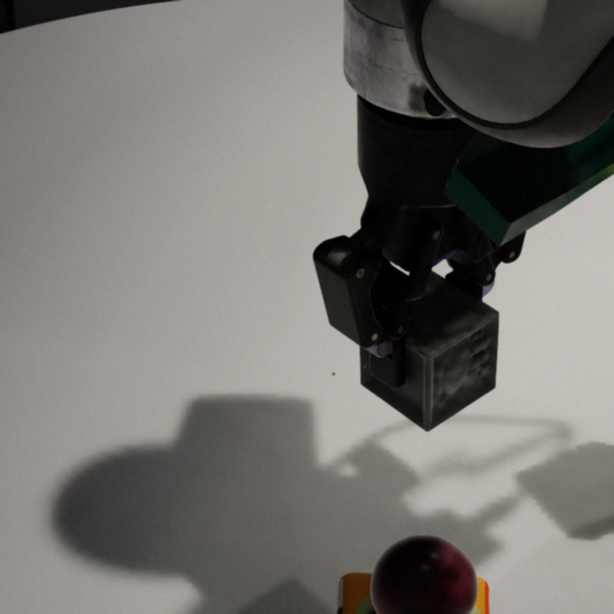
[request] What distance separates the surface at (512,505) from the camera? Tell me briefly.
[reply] 1057 mm.
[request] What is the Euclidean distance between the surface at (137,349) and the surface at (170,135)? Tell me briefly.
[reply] Straight line: 258 mm.
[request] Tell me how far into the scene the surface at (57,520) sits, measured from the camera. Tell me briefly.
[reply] Maybe 1054 mm.
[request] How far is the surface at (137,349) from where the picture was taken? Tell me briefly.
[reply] Maybe 1175 mm.
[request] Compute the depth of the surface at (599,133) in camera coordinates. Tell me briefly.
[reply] Roughly 806 mm.
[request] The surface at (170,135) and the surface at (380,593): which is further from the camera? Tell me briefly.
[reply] The surface at (170,135), by depth.
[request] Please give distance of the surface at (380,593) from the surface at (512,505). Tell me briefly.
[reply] It's about 222 mm.
